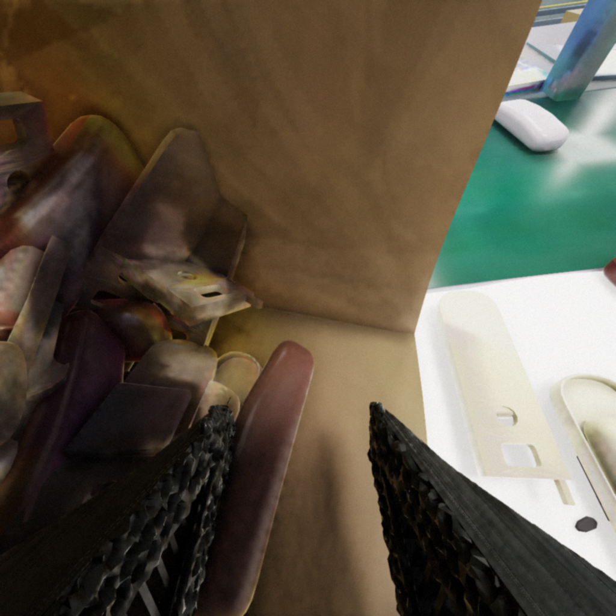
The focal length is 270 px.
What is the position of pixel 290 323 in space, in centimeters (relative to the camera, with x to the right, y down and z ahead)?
(-1.1, 1.0, 17.7)

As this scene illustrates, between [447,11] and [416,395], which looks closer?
[447,11]

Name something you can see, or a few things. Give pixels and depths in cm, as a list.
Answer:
- elongated rounded block [536,136]: 27.6 cm

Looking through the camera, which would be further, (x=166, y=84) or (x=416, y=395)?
(x=416, y=395)

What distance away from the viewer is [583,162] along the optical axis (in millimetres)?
271

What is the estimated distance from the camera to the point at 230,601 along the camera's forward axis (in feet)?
0.258

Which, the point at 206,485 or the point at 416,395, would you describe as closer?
the point at 206,485

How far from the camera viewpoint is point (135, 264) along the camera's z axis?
120 mm

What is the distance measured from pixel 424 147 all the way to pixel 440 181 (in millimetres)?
14

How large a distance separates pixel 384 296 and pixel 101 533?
13.4 centimetres

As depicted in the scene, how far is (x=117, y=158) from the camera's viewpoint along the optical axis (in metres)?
0.118

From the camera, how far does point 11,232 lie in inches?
3.87

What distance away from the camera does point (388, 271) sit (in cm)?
13.2

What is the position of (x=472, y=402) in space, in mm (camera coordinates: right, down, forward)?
(80, 46, 130)

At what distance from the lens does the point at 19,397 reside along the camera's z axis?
78 mm

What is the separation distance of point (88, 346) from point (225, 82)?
0.381 feet

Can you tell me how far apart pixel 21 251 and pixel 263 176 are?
0.096 meters

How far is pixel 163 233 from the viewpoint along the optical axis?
0.412 feet
